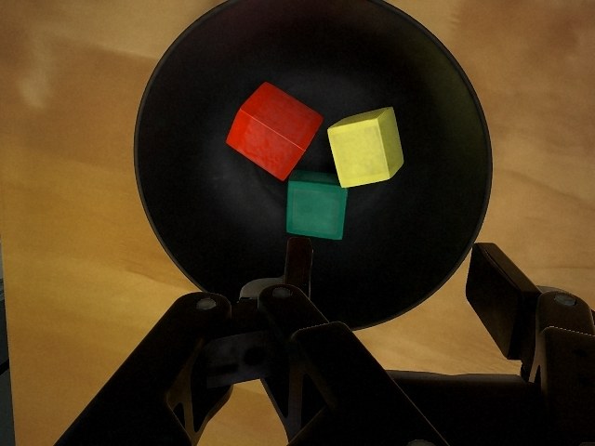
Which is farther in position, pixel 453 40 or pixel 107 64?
pixel 107 64

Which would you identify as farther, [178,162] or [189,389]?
[178,162]

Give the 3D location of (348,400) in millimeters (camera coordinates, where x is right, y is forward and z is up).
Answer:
(8, 78, -30)

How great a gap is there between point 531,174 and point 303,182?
0.425ft

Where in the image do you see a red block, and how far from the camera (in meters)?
[283, 137], 0.240 meters

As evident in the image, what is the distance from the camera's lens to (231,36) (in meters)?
0.233

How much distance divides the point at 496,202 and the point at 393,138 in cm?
7.5

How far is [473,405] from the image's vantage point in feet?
0.284

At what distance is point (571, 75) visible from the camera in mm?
243

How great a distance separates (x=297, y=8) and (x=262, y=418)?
0.304 metres

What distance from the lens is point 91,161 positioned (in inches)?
12.45

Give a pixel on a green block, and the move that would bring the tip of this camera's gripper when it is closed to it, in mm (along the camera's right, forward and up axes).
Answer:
(310, 211), offset (-24, 101, 20)

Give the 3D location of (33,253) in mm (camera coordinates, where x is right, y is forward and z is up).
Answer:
(-201, 356, -23)

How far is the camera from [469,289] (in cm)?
16.2

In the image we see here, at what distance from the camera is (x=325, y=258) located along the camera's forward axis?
29.4 centimetres

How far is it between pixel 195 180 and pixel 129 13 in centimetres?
10.4

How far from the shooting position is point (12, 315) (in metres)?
0.386

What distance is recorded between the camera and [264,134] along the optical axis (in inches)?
9.60

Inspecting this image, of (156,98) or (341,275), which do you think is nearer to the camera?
(156,98)

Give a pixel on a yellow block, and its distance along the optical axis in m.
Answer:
[355, 157], 0.249 m
